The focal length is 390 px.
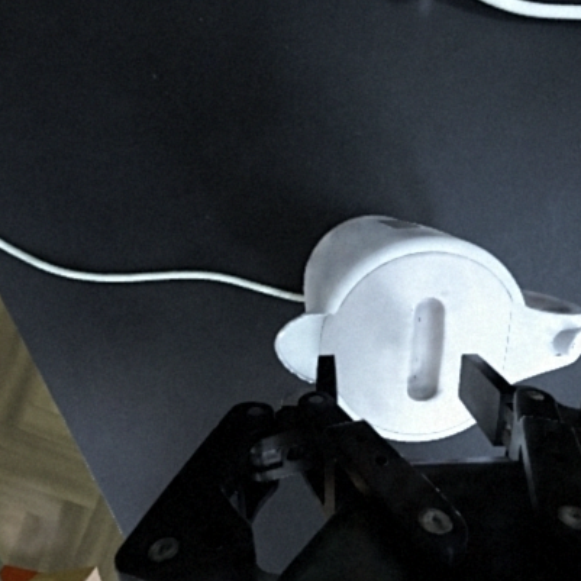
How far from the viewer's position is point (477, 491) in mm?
77

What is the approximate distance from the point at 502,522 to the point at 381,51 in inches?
14.46

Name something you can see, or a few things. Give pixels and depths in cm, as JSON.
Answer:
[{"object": "power strip cable", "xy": [512, 3], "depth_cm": 30.8}]

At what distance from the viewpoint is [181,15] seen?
0.345 m

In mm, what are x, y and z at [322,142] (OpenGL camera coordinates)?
(33, 129, -356)

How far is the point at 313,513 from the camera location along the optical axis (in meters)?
0.436

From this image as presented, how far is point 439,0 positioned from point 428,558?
0.403m

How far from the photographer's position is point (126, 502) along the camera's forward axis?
0.446m

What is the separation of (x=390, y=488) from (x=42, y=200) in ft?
1.346

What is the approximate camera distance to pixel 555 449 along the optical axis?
0.079 m

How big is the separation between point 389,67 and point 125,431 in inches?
17.42

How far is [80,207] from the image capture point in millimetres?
382

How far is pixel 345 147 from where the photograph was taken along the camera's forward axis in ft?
1.164

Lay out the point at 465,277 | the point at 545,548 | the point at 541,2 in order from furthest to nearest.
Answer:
the point at 541,2
the point at 465,277
the point at 545,548

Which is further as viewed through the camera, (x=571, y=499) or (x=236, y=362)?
(x=236, y=362)

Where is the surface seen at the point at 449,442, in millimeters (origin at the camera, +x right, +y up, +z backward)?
(184, -176, -407)

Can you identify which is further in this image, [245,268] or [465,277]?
[245,268]

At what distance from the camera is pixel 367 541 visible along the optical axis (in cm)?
6.7
